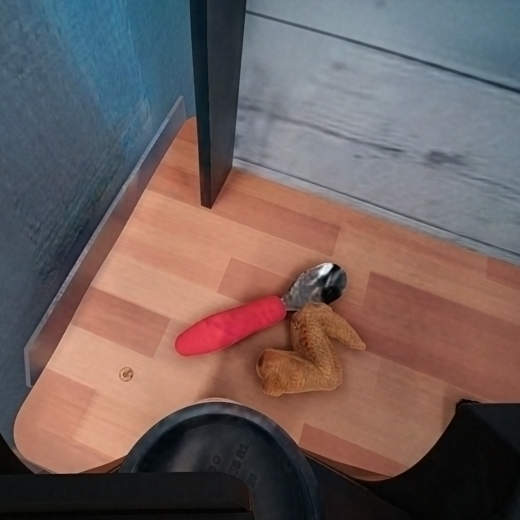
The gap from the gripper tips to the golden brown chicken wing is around 62 mm.
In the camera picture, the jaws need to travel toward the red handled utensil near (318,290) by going up.
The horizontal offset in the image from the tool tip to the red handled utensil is 74 mm right.
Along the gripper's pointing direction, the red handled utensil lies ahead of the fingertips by 95 mm.
